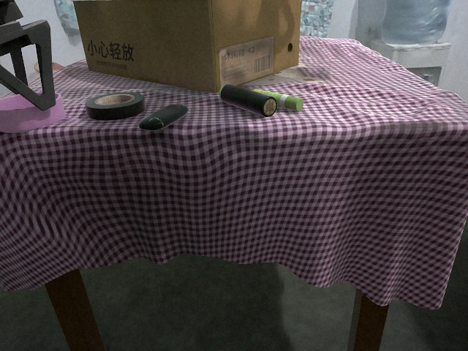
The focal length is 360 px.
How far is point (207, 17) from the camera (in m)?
0.410
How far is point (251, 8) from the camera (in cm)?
45.4
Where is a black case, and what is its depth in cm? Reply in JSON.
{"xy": [161, 115], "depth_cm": 33.9}
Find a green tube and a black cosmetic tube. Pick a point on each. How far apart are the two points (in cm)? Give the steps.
Green tube: pixel (297, 102), depth ≈ 36.4 cm
Black cosmetic tube: pixel (222, 93), depth ≈ 39.7 cm
Difference across the image ≈ 7.8 cm
Depth difference = 39.7 - 36.4 = 3.3 cm
Straight-line distance = √(difference across the image² + depth difference²) = √(7.8² + 3.3²) = 8.5 cm
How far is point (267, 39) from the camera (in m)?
0.497
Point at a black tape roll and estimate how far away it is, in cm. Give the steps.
Location: (131, 105)
Opposite edges: (86, 111), (144, 101)
Apparent size = √((144 - 86)² + (111 - 101)²) = 59 px
True size ≈ 6.1 cm
Depth = focal length × true size / apparent size = 360 × 6.1 / 59 = 37.2 cm
